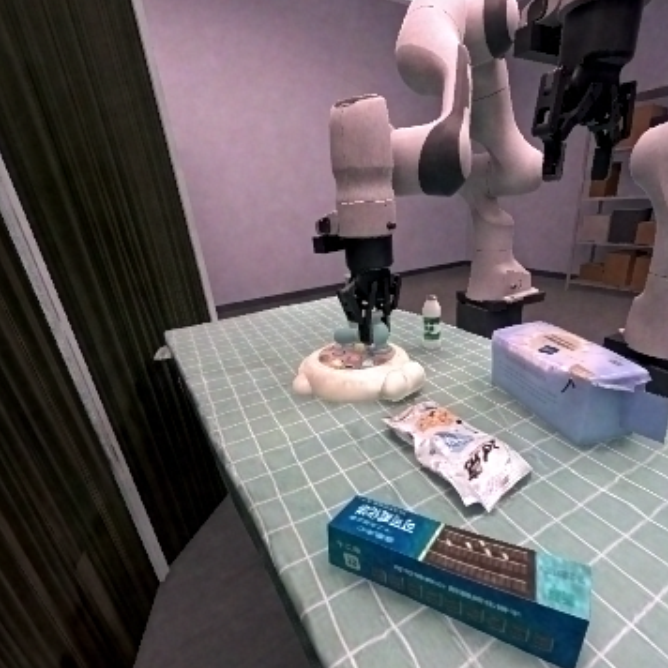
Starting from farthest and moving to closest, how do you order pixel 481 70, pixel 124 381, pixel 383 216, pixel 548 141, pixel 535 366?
pixel 124 381 → pixel 481 70 → pixel 383 216 → pixel 535 366 → pixel 548 141

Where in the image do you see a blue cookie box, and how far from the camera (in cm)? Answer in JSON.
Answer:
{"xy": [425, 556], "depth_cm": 26.5}

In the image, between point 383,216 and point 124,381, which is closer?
point 383,216

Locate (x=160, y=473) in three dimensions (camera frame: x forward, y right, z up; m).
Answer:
(1.195, -0.477, -0.435)

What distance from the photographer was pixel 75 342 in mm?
970

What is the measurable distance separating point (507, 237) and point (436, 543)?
89.9 centimetres

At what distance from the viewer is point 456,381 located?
61.5cm

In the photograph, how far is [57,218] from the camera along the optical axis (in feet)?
3.116

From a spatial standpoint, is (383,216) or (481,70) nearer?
(383,216)

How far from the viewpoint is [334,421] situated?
0.554 metres

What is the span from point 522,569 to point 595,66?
496mm

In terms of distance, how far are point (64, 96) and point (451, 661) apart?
4.037ft

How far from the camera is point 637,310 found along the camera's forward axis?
0.607m

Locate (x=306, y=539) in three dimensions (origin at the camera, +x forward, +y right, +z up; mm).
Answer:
(356, -14, -204)

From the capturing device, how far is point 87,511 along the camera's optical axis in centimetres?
90.8

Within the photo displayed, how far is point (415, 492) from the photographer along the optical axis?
39.0 centimetres

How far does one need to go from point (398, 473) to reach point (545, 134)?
0.415m

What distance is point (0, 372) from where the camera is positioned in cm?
76.1
